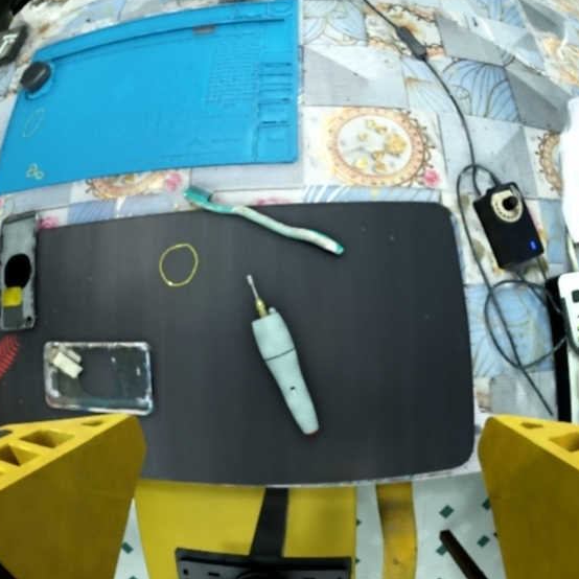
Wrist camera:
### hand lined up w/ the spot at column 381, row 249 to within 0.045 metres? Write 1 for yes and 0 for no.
0

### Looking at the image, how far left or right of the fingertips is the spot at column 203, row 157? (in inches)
Left by 5.1 inches.

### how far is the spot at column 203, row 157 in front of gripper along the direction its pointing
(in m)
0.364 metres.

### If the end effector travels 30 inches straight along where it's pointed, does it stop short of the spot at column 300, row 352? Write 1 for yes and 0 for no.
0

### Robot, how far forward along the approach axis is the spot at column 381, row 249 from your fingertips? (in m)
0.315 metres.

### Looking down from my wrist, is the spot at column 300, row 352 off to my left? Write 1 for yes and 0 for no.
1

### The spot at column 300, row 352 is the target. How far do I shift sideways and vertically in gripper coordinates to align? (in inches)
Left by 0.5 inches, then down by 4.9 inches.

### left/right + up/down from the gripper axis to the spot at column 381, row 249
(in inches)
Right by 3.0 inches, then down by 1.1 inches.

